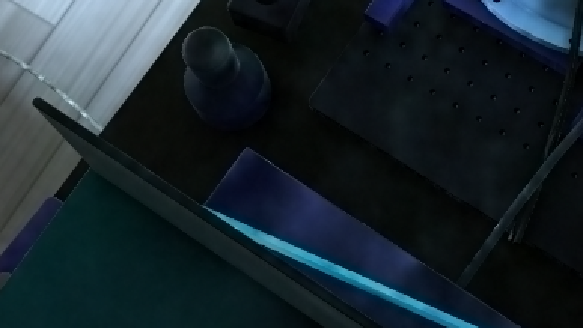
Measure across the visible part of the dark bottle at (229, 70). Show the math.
Physical span: about 7.6 cm
Edges: (194, 106), (251, 49)
Span in pixels = sqrt((251 - 194)^2 + (106 - 49)^2) = 81 px
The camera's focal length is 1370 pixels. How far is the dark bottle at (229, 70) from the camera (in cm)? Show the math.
Distance from the camera = focal length * physical span / span in pixels = 1370 * 7.6 / 81 = 128.5 cm
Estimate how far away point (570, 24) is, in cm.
123.8
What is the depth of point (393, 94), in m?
1.295
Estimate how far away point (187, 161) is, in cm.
132.8
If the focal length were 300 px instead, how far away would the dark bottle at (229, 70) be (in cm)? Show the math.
Distance from the camera = focal length * physical span / span in pixels = 300 * 7.6 / 81 = 28.1 cm
